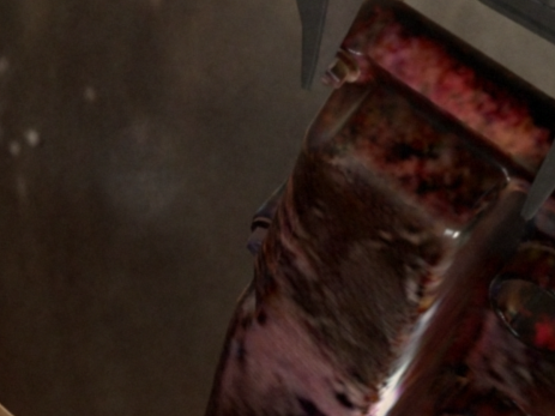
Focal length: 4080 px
Q: Please report the distance between the lens and the point at (225, 77). Use centimeters. Answer in JSON.
A: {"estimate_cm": 161}
Q: Who's farther from the camera here, the point at (163, 23) or the point at (535, 380)? Answer in JSON.
A: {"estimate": "point at (163, 23)"}
Q: what is distance of the point at (294, 104) to the camera
Use centimeters. Answer in JSON.
A: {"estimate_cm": 162}
Q: Check whether the distance from the camera to the point at (23, 47) is below 100cm. Answer in JSON.
A: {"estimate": false}
Q: depth of the point at (266, 366)
Use centimeters. Answer in JSON.
A: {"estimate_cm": 128}
Q: How far is it from the point at (23, 47) over to the point at (163, 23)? Use centimeters. Answer in JSON.
A: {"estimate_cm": 7}
